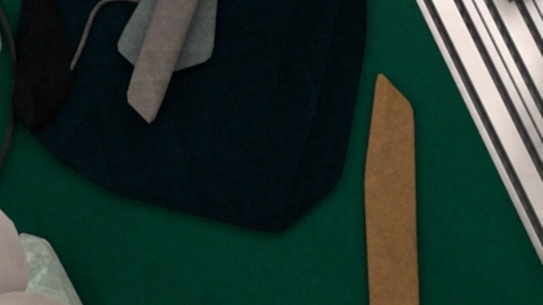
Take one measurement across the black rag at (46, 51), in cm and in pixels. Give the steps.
Physical span ~ 5.2 cm
Endpoints: (21, 48), (73, 56)
Span in pixels = sqrt((73 - 21)**2 + (56 - 48)**2) = 53 px
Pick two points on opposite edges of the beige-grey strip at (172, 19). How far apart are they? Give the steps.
Physical span ~ 3.7 cm
Endpoints: (153, 12), (189, 25)
Span in pixels = sqrt((189 - 153)**2 + (25 - 12)**2) = 38 px
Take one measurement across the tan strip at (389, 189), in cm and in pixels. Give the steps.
Physical span ~ 4.8 cm
Endpoints: (365, 190), (415, 189)
Span in pixels = sqrt((415 - 365)**2 + (190 - 189)**2) = 50 px
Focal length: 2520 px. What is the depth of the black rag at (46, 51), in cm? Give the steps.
Depth = focal length * physical span / span in pixels = 2520 * 5.2 / 53 = 247.2 cm
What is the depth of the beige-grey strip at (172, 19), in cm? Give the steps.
Depth = focal length * physical span / span in pixels = 2520 * 3.7 / 38 = 245.4 cm
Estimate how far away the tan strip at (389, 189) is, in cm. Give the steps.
Depth = focal length * physical span / span in pixels = 2520 * 4.8 / 50 = 241.9 cm
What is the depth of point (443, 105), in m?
2.48
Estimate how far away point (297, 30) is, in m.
2.50
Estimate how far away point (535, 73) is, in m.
2.51
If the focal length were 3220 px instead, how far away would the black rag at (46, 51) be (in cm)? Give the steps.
Depth = focal length * physical span / span in pixels = 3220 * 5.2 / 53 = 315.9 cm
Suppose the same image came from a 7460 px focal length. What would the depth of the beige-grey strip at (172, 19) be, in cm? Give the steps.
Depth = focal length * physical span / span in pixels = 7460 * 3.7 / 38 = 726.4 cm
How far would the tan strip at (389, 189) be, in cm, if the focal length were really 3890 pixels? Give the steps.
Depth = focal length * physical span / span in pixels = 3890 * 4.8 / 50 = 373.4 cm
